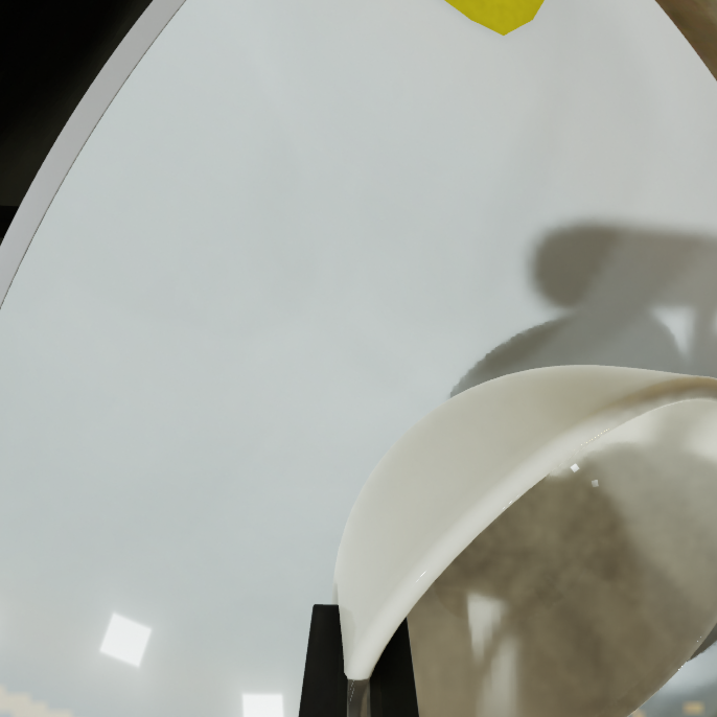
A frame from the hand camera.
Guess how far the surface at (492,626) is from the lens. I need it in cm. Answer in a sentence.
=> The estimated depth of the surface at (492,626) from the camera is 13.2 cm.
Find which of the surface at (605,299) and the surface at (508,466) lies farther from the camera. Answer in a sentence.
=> When the surface at (605,299) and the surface at (508,466) are compared by camera distance, the farther is the surface at (605,299).
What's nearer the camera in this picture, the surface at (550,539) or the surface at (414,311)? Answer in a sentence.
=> Looking at the surface at (550,539) and the surface at (414,311), the camera sits closer to the surface at (550,539).
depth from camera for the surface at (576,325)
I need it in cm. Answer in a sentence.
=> The distance between the lens and the surface at (576,325) is 18.4 cm.
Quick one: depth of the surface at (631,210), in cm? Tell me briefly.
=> The depth of the surface at (631,210) is 17.9 cm.
